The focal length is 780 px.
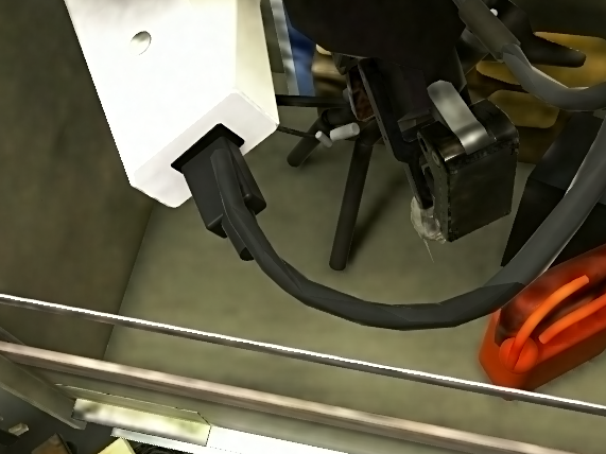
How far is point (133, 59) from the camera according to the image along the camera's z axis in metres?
0.20

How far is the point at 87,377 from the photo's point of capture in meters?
0.46

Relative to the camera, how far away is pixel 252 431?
50.7cm

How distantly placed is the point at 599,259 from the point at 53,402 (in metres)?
0.36

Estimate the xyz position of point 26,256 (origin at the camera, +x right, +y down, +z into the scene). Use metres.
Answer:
(-0.167, 0.017, 0.467)

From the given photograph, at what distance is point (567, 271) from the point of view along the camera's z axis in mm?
434

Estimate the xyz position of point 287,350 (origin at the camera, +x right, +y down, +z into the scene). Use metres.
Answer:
(-0.007, 0.053, 0.336)

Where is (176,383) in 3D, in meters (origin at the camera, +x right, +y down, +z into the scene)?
(-0.067, 0.082, 0.412)

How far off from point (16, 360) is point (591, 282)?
328 millimetres

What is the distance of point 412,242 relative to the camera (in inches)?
24.34

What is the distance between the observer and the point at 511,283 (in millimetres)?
124

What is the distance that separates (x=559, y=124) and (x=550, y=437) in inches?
8.88

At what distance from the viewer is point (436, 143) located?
0.25 m

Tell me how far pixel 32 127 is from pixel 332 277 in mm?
262

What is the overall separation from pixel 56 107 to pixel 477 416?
0.35 meters

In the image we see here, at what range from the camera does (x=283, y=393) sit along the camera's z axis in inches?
22.72

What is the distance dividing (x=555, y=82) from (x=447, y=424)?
436mm

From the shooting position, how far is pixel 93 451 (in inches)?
63.33
